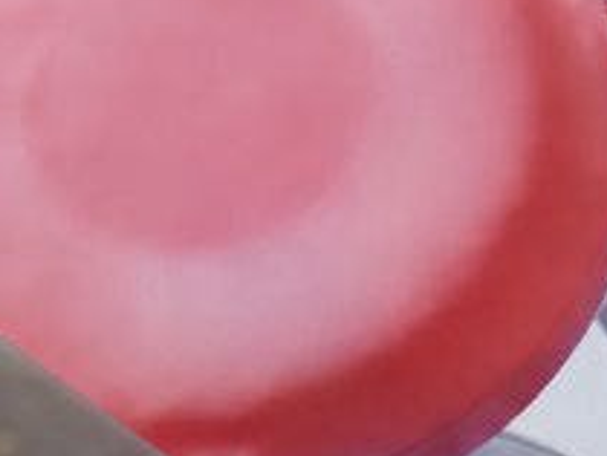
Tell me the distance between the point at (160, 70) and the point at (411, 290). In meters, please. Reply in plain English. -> Measured in 3D, the distance from the point at (160, 70) to the point at (411, 290) is 0.15 meters.
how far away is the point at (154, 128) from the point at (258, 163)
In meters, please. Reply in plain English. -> Taking depth into account, the point at (258, 163) and the point at (154, 128) are 0.05 meters apart.
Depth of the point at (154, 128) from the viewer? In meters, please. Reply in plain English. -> The distance between the lens and the point at (154, 128) is 2.29 meters.
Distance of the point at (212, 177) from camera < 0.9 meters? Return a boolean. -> False
